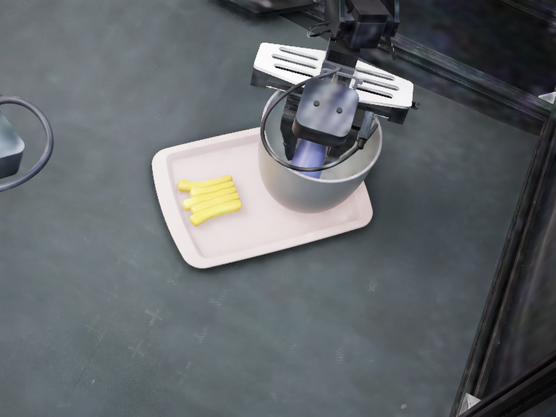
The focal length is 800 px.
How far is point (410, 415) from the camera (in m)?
0.786
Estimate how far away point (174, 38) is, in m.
0.961
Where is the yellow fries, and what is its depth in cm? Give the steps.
Location: (213, 192)
Opposite edges: (182, 205), (235, 186)
Span in the image = sqrt((235 - 182)^2 + (205 - 186)^2) = 56 px
Actual span: about 6.1 cm
Depth = focal length * actual span / span in the image = 800 * 6.1 / 56 = 87.1 cm
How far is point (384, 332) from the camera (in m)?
0.824
